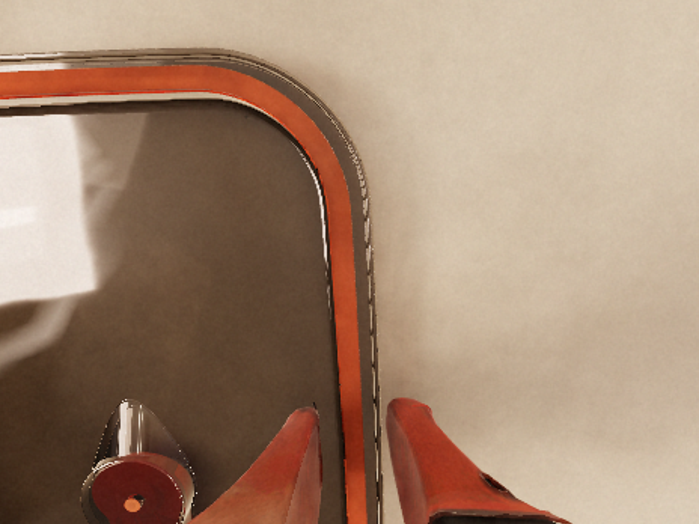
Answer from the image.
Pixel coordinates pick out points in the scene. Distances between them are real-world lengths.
distance from the point at [692, 107] to the point at [448, 449] is roughly 4.5 in
The camera is separated from the point at [641, 270] by 4.9 in.
The distance between the camera and the point at [448, 449] comes out to 3.3 in.
Between the point at [345, 194] and the point at [392, 294], the object deeper in the scene is the point at [392, 294].
Measured from the camera, the point at [692, 107] is 4.4 in away.
